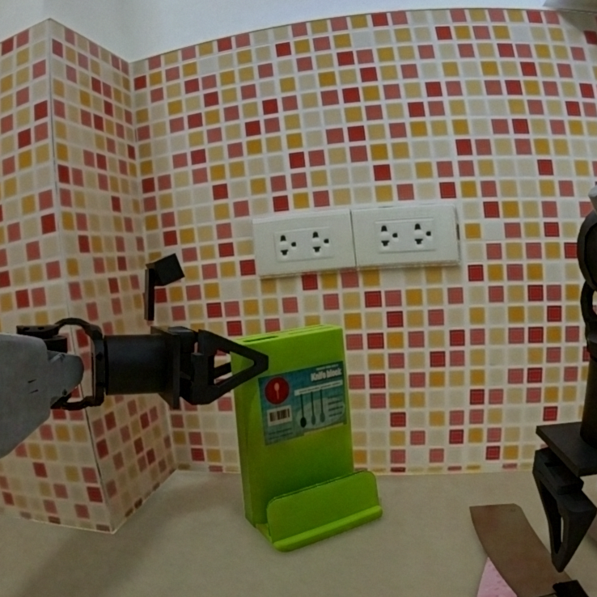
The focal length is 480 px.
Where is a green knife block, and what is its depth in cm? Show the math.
Position in the image: (290, 425)
Endpoints: (275, 331), (319, 541)
Span in pixels = sqrt((319 - 275)**2 + (541 - 331)**2) = 215 px
Actual span ~ 21.9 cm
Distance = focal length * actual span / span in pixels = 480 * 21.9 / 215 = 48.9 cm
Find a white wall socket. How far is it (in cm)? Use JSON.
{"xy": [412, 238], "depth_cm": 51.6}
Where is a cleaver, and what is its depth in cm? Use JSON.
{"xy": [528, 567], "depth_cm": 35.6}
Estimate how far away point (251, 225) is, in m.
0.566
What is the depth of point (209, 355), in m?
0.430
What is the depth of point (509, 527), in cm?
42.7
